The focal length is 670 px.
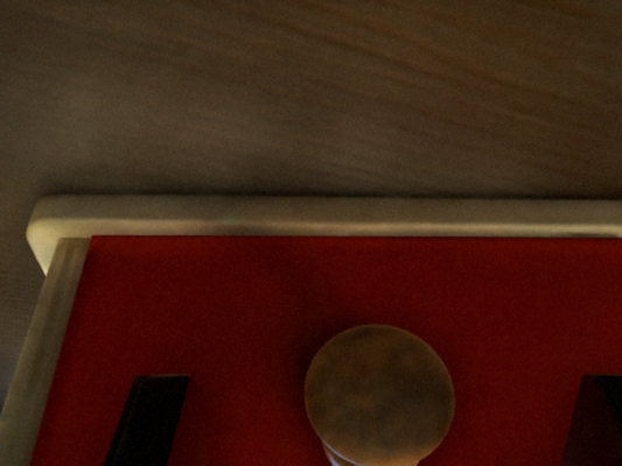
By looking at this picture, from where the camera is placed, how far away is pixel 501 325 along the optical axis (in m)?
0.13

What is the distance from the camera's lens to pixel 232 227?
0.480ft

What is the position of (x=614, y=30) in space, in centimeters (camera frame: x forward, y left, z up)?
(11.8, -5.4, 3.6)

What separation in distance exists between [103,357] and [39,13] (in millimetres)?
63

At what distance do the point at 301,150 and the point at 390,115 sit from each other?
20 mm

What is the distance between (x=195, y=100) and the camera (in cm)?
13.2

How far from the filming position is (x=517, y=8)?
0.12m

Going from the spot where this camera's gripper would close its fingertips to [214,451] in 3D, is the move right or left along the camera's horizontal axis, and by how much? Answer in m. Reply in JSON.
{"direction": "left", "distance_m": 0.027}

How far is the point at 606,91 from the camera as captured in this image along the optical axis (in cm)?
12.8

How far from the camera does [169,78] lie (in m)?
0.13

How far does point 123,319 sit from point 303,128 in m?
0.05

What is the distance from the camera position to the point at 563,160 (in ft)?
0.47

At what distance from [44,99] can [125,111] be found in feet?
0.05

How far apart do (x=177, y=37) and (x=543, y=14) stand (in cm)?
6.4

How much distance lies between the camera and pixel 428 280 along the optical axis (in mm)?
138

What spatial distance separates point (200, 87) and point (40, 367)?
0.06 metres

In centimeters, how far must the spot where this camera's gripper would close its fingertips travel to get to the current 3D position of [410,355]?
1.1

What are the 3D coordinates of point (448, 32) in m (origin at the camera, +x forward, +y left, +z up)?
(0.119, -0.024, 0.036)

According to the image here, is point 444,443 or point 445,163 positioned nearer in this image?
point 444,443

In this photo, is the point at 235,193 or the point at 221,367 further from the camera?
the point at 235,193

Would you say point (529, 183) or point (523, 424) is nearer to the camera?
point (523, 424)

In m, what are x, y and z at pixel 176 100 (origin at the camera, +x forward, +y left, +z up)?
(0.132, 0.026, 0.026)

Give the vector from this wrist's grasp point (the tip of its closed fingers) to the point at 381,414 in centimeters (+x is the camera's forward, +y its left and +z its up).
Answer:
(0.1, 0.0, -0.1)

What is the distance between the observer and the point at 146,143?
0.462 ft
